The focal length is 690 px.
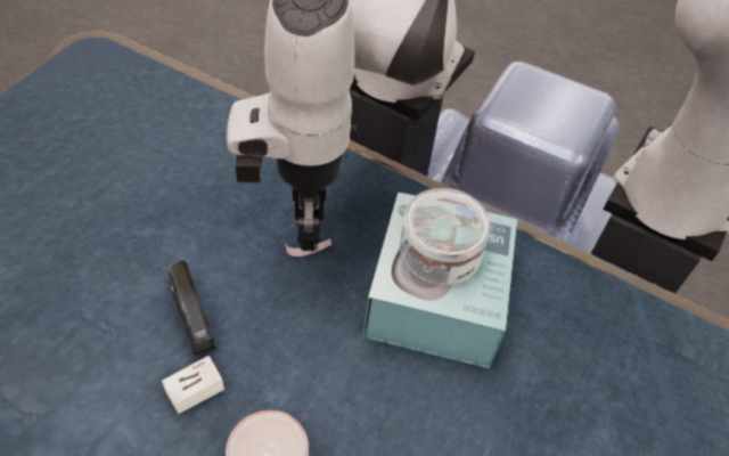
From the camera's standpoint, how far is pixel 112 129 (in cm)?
109.8

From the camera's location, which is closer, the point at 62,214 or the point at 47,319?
the point at 47,319

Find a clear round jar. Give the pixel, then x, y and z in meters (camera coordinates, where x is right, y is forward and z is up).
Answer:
[449,275], at (0.100, 0.815, -0.056)

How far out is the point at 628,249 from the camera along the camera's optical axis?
107.2 centimetres

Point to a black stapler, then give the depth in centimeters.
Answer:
(189,319), 84.1 centimeters

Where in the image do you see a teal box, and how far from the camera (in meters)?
(395, 306), 0.823 meters

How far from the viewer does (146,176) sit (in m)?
1.041

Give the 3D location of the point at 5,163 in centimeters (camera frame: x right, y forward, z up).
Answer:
(-54.1, 103.8, 9.7)

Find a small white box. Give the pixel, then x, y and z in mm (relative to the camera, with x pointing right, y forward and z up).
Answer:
[185,382], at (-210, 806, -180)

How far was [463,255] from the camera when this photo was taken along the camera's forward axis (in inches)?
31.02

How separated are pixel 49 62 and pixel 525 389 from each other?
3.116ft

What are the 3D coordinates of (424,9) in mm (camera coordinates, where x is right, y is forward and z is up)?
(59, 676, 214)

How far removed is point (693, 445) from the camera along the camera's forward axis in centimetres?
82.8

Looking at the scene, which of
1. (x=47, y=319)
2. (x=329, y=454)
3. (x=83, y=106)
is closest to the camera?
(x=329, y=454)

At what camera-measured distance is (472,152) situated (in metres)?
1.178

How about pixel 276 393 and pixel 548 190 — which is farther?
pixel 548 190

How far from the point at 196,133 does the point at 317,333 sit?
1.358ft

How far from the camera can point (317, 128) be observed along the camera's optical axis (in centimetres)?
69.2

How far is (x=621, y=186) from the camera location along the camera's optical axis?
106.4cm

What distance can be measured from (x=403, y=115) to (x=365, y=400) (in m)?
0.523

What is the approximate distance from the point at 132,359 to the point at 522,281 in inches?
20.73
